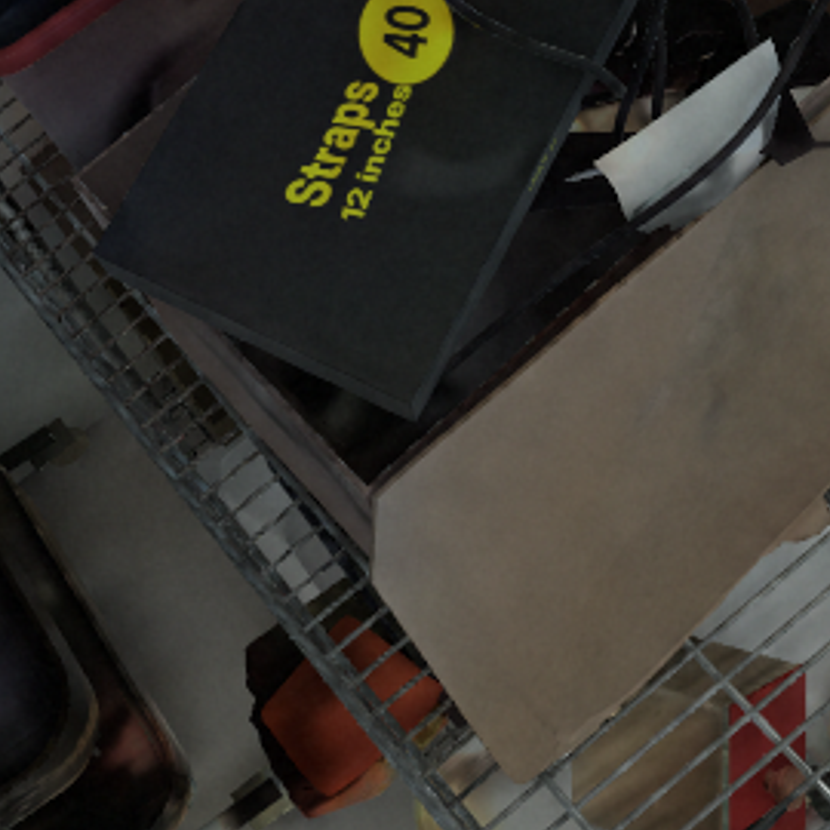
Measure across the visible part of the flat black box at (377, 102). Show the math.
Real size ~ 15.9 cm
Endpoints: (227, 24), (538, 187)
Size in pixels = sqrt((538 - 227)**2 + (187 - 24)**2) = 351 px
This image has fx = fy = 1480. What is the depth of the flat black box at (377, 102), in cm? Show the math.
Depth = focal length * real size / size in pixels = 1480 * 15.9 / 351 = 67.0 cm
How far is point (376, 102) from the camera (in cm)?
64.7
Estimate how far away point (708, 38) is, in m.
0.71
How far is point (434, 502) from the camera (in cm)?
63.5
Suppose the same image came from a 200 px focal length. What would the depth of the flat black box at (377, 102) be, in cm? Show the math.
Depth = focal length * real size / size in pixels = 200 * 15.9 / 351 = 9.1 cm
